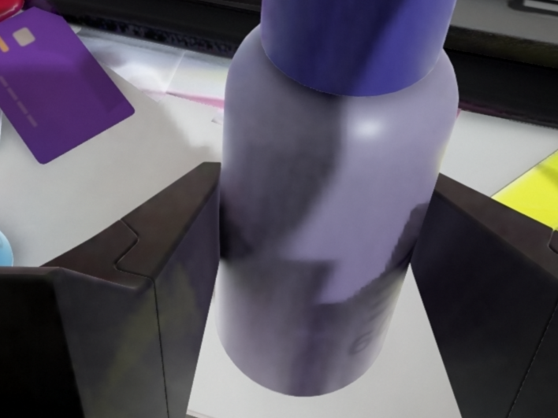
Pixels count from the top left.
1. What's the camera depth reading for the purple card at (86,101)?
A. 0.263 m
B. 0.513 m
A.
2. What's the camera depth reading for the spot at (475,59)?
A. 0.157 m
B. 0.279 m
B.
3. What's the camera depth reading for the spot at (299,73)?
A. 0.126 m
B. 0.063 m
B.
4. What's the camera depth reading for the spot at (75,396)?
A. 0.018 m
B. 0.042 m
C. 0.011 m
D. 0.027 m
B.
5. What's the camera depth reading for the spot at (177,15)?
A. 0.502 m
B. 0.280 m
B.
